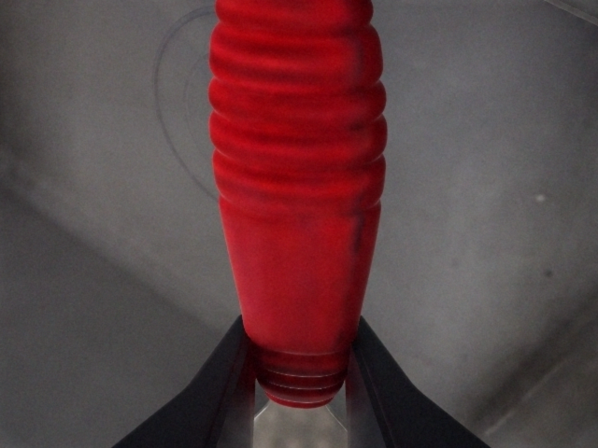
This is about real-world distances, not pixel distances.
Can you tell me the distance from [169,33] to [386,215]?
6.4cm

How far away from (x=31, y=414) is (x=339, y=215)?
128 mm

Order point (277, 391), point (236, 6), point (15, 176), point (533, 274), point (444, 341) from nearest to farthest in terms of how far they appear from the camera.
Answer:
1. point (236, 6)
2. point (277, 391)
3. point (533, 274)
4. point (444, 341)
5. point (15, 176)

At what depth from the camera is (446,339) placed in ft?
0.53

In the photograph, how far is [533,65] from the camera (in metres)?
0.11

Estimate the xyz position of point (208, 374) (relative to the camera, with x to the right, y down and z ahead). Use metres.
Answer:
(-0.012, 0.021, 0.091)

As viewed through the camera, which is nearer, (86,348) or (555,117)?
(555,117)

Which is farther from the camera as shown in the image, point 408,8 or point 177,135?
point 177,135

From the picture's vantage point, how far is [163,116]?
16.8 cm

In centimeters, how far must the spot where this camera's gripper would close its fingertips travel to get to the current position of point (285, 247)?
3.6

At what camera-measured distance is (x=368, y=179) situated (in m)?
0.08

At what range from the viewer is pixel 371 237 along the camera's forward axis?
8.8cm

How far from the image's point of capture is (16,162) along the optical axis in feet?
0.71

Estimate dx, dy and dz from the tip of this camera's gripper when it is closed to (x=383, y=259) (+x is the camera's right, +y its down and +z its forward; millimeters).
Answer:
(19, -13, 41)

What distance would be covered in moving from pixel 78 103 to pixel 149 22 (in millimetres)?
42

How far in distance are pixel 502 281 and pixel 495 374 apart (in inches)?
1.18

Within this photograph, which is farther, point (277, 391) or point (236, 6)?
point (277, 391)

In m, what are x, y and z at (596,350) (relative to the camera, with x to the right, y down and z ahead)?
(0.064, 0.027, 0.141)

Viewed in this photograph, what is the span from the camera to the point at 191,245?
193 millimetres

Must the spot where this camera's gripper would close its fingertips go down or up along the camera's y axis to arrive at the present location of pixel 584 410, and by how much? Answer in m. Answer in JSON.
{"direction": "down", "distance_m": 0.021}

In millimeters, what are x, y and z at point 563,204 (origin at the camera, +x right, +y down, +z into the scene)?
(50, -4, 126)

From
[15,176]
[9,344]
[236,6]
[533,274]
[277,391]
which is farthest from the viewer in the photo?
[15,176]

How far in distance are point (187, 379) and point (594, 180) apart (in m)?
0.12

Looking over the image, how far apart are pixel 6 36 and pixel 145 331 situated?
0.09m

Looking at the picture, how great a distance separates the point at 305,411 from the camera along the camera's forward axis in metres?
0.13

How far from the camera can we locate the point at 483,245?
0.14 metres

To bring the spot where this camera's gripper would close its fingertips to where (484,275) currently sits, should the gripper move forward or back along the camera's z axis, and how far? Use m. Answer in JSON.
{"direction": "forward", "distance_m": 0.028}
